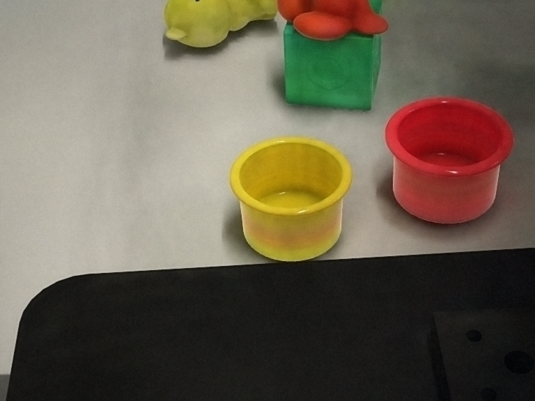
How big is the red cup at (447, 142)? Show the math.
Actual span: about 7.3 cm
Edge pixels: (422, 219), (462, 99)
Span in pixels = sqrt((462 - 422)^2 + (219 - 99)^2) = 126 px
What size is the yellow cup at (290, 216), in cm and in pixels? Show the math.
Actual span: about 6.9 cm
Edge pixels: (290, 137), (290, 261)
Span in pixels = 261 - 137 = 124 px
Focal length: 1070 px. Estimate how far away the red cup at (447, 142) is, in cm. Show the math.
Distance = focal length * actual span / span in pixels = 1070 * 7.3 / 126 = 62.0 cm
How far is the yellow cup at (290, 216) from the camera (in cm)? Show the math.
Distance = focal length * actual span / span in pixels = 1070 * 6.9 / 124 = 59.5 cm
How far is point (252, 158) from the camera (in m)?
0.58
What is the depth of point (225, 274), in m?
0.41
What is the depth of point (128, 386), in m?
0.37
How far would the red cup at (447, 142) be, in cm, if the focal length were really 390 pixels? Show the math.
Distance = focal length * actual span / span in pixels = 390 * 7.3 / 126 = 22.6 cm
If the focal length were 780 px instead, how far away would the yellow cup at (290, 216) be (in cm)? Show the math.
Distance = focal length * actual span / span in pixels = 780 * 6.9 / 124 = 43.4 cm
